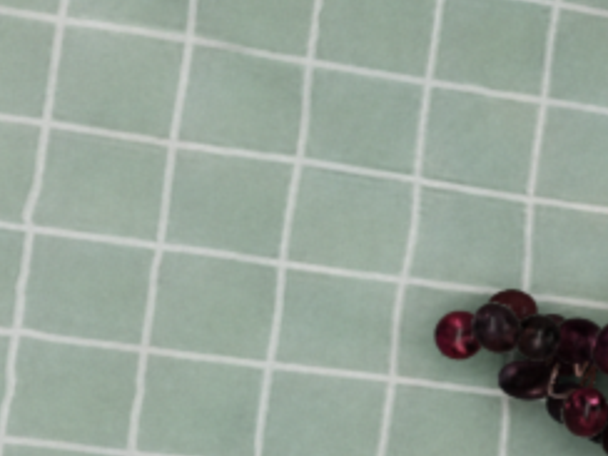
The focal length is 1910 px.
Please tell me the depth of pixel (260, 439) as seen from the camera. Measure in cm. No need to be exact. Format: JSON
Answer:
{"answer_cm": 72}
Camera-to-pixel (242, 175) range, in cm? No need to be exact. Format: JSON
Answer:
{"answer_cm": 72}
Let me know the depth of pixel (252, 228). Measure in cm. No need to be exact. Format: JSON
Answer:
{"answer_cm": 72}
